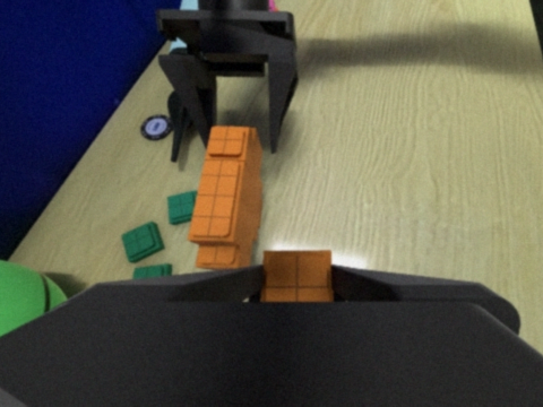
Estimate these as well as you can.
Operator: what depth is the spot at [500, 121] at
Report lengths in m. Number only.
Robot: 0.252
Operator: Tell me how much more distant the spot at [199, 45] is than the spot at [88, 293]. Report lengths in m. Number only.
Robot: 0.179
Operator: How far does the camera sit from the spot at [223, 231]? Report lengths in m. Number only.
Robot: 0.156
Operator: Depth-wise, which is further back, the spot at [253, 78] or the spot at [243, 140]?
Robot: spot at [253, 78]
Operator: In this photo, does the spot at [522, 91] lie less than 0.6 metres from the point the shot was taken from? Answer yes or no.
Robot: yes
